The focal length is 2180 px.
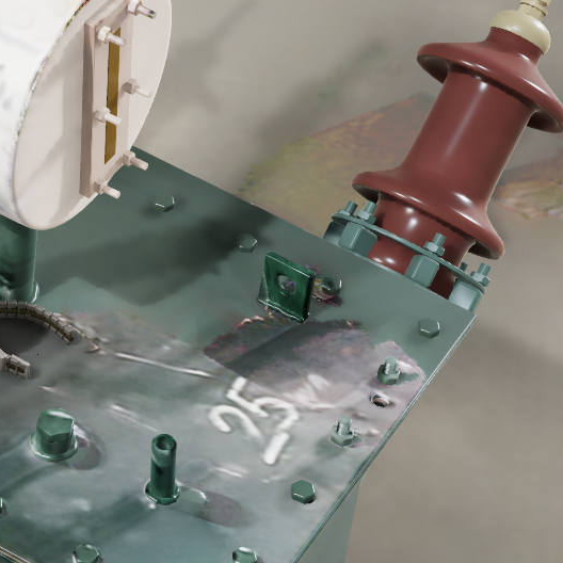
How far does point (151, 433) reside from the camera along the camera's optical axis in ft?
4.99

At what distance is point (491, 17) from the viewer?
10.321 feet

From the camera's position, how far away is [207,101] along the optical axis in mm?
2966

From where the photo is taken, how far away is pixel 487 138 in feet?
5.73

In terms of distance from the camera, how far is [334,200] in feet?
9.36

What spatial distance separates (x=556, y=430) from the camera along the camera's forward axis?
102.67 inches

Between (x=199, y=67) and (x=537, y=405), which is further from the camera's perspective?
(x=199, y=67)

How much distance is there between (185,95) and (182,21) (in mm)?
157

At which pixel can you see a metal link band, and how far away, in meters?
(3, 360), 1.535 meters

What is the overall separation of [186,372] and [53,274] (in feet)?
0.45

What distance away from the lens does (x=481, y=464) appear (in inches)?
100.83

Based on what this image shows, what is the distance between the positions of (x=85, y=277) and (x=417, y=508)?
3.171 feet

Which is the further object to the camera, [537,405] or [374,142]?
[374,142]

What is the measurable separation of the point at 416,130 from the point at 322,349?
1387 millimetres

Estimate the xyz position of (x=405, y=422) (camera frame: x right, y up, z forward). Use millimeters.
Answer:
(148, -168, 2596)

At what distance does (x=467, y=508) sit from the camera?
2.51 metres

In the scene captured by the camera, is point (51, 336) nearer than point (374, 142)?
Yes

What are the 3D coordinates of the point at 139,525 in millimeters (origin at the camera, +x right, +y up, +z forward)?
(-95, -163, 1459)
